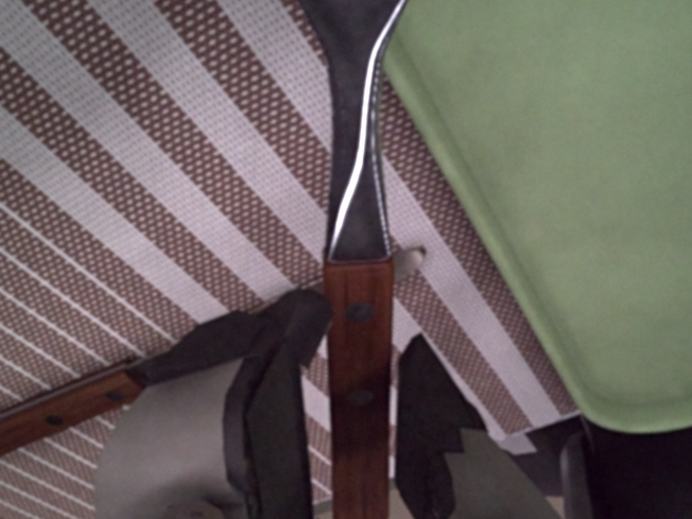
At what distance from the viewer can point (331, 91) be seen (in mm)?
89

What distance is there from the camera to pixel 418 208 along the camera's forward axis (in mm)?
168

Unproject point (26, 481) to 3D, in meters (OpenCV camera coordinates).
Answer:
(-0.131, 0.091, 0.250)

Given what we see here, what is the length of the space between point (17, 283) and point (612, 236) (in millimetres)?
171

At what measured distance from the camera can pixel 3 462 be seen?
0.240m

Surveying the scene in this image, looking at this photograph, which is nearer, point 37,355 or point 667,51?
point 667,51

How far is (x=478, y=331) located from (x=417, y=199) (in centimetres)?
5.9

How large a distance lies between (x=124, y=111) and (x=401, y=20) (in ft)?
0.221

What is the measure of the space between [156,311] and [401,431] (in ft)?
0.352

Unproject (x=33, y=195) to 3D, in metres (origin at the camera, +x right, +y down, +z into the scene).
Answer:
(-0.081, -0.016, 0.160)

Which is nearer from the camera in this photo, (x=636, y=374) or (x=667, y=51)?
(x=667, y=51)

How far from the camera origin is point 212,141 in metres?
0.152

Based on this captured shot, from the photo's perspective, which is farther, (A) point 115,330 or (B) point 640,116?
(A) point 115,330

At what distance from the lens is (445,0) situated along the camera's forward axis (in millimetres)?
128

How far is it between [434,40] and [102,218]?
9.7 cm

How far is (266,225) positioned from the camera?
170 millimetres

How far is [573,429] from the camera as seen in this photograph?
0.859 metres

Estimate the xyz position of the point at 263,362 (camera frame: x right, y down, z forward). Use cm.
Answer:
(-1.2, 1.5, 9.1)

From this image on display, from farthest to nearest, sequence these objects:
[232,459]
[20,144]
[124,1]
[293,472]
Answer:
[20,144]
[124,1]
[293,472]
[232,459]

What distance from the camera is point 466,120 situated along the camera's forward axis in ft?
0.481

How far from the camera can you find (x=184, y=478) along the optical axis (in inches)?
3.14

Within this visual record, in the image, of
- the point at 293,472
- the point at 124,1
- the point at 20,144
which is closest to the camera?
the point at 293,472

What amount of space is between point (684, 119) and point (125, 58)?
131 mm
